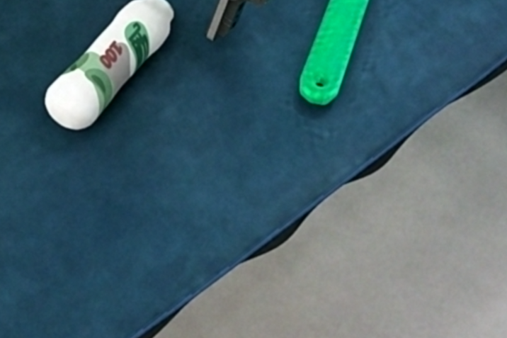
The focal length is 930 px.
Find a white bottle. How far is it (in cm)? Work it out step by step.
Pixel: (139, 31)
Edges: (92, 44), (129, 77)
Span in the image = sqrt((129 - 92)^2 + (77 - 44)^2) = 50 px
Physical span: about 3.2 cm
Depth = focal length * physical span / span in the image = 930 * 3.2 / 50 = 59.5 cm
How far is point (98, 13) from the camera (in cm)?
67.5
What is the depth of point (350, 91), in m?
0.673
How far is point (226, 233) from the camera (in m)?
0.610
